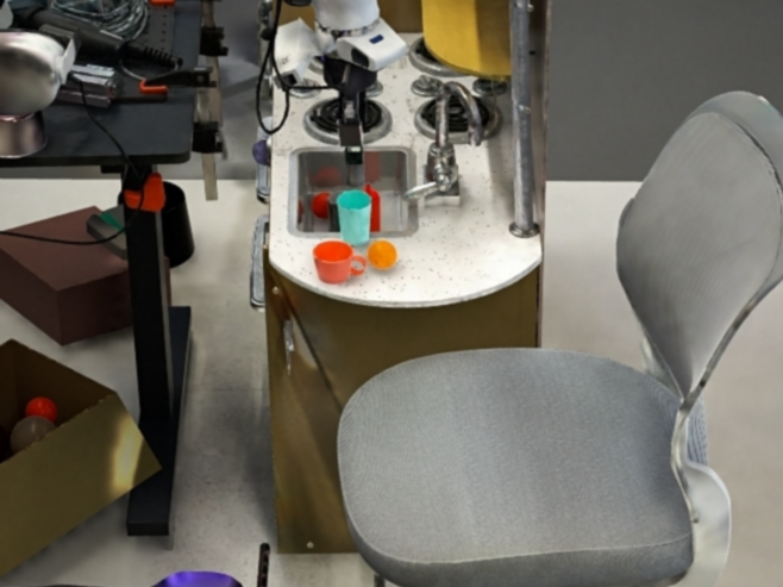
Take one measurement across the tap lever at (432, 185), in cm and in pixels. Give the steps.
Physical size ~ 7.1 cm
Edges: (411, 201), (451, 172)
Apparent size = sqrt((451 - 411)**2 + (201 - 172)**2) = 49 px
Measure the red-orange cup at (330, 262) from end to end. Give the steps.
Physical size ~ 6.1 cm
Edges: (315, 266), (357, 256)
Apparent size = sqrt((357 - 315)**2 + (266 - 256)**2) = 43 px
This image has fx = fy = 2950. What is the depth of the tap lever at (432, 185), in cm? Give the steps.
Distance from the camera = focal length * physical size / apparent size = 2950 * 7.1 / 49 = 427.4 cm
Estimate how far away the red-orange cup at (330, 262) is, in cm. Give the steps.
Distance from the camera = focal length * physical size / apparent size = 2950 * 6.1 / 43 = 418.5 cm
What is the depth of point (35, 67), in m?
4.027
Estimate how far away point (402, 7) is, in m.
4.659
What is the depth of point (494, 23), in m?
4.199
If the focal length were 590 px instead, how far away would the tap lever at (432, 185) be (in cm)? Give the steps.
Distance from the camera = focal length * physical size / apparent size = 590 * 7.1 / 49 = 85.5 cm
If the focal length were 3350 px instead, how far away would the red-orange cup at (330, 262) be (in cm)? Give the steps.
Distance from the camera = focal length * physical size / apparent size = 3350 * 6.1 / 43 = 475.2 cm
